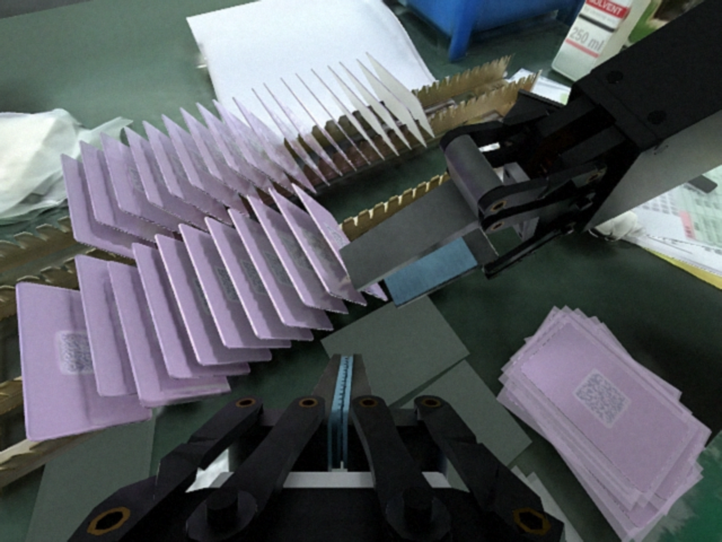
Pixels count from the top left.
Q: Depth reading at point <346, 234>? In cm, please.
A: 24.5 cm
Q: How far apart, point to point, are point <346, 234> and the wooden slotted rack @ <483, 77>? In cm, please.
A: 27.0 cm
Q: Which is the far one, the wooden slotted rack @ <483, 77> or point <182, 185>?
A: The wooden slotted rack @ <483, 77>
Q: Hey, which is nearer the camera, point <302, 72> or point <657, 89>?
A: Point <657, 89>
